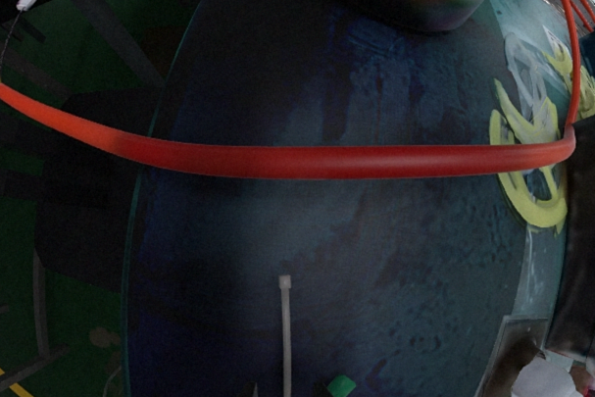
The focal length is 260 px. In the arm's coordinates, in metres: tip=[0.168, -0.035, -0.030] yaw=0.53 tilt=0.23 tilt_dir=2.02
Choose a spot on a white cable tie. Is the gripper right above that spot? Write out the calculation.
White cable tie: pixel (285, 324)
Spot straight below the gripper: (282, 357)
Error right in the image ≈ 0.002 m
Error up in the image ≈ 0.019 m
Image right, in the arm's axes = (cos(yaw), sin(yaw)) = (cos(0.53), sin(0.53)) = (0.863, 0.506)
Image up, in the arm's axes = (-sin(yaw), cos(yaw)) = (-0.506, 0.863)
Move = error right × image right + error up × image up = 0.002 × (0.863, 0.506) + 0.019 × (-0.506, 0.863) = (-0.008, 0.017) m
Goal = tip + move = (0.168, -0.035) + (-0.008, 0.017) = (0.160, -0.018) m
Distance to move = √((-0.008)² + 0.017²) = 0.019 m
Lined up (within 0.02 m)? 0.019 < 0.02, so yes
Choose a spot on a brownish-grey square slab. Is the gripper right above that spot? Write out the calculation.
Brownish-grey square slab: pixel (524, 336)
Spot straight below the gripper: (282, 357)
Error right in the image ≈ 0.169 m
Error up in the image ≈ -0.019 m (measured parallel to the ground, though from here the point appears above the landing spot)
Image right, in the arm's axes = (cos(yaw), sin(yaw)) = (cos(0.53), sin(0.53)) = (0.863, 0.506)
Image up, in the arm's axes = (-sin(yaw), cos(yaw)) = (-0.506, 0.863)
Move = error right × image right + error up × image up = 0.169 × (0.863, 0.506) + (-0.019) × (-0.506, 0.863) = (0.155, 0.069) m
Goal = tip + move = (0.168, -0.035) + (0.155, 0.069) = (0.323, 0.034) m
Distance to move = √(0.155² + 0.069²) = 0.170 m
Lined up (within 0.02 m)? 0.170 ≥ 0.02, so no
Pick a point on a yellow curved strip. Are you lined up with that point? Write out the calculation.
Yellow curved strip: pixel (529, 210)
Spot straight below the gripper: (282, 357)
Error right in the image ≈ 0.155 m
Error up in the image ≈ 0.069 m
Image right, in the arm's axes = (cos(yaw), sin(yaw)) = (cos(0.53), sin(0.53)) = (0.863, 0.506)
Image up, in the arm's axes = (-sin(yaw), cos(yaw)) = (-0.506, 0.863)
Move = error right × image right + error up × image up = 0.155 × (0.863, 0.506) + 0.069 × (-0.506, 0.863) = (0.099, 0.138) m
Goal = tip + move = (0.168, -0.035) + (0.099, 0.138) = (0.267, 0.103) m
Distance to move = √(0.099² + 0.138²) = 0.170 m
Lined up (within 0.02 m)? 0.170 ≥ 0.02, so no
